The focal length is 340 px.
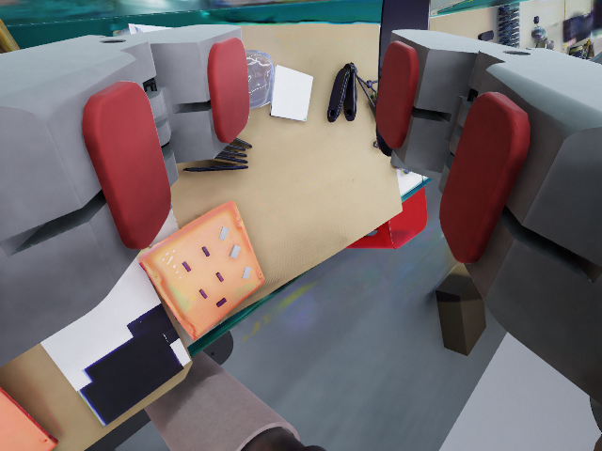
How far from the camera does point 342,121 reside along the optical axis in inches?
26.37

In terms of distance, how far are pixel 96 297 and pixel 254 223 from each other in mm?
494

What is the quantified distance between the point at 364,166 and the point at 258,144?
0.277 metres

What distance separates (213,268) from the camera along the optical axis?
0.492 metres

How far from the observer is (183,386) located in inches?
24.01

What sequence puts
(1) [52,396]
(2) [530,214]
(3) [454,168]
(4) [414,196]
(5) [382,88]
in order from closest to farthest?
(2) [530,214] → (3) [454,168] → (5) [382,88] → (1) [52,396] → (4) [414,196]

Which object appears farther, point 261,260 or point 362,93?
point 362,93

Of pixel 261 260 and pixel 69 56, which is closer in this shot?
pixel 69 56

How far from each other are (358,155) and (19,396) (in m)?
0.646

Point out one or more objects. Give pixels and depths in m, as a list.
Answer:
- small orange tray [194,253]: 0.470 m
- small white box [297,101]: 0.581 m

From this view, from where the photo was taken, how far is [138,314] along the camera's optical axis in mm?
444

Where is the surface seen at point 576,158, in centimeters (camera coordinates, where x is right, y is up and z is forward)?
(3.5, 0.9, 4.3)

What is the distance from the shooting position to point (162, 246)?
0.440 m

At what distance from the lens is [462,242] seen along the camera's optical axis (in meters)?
0.066

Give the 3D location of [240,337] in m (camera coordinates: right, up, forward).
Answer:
(-0.265, -0.491, 1.473)

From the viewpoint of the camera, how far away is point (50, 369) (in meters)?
0.387

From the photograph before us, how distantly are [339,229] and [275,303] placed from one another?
981 millimetres

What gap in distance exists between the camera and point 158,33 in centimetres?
10.4
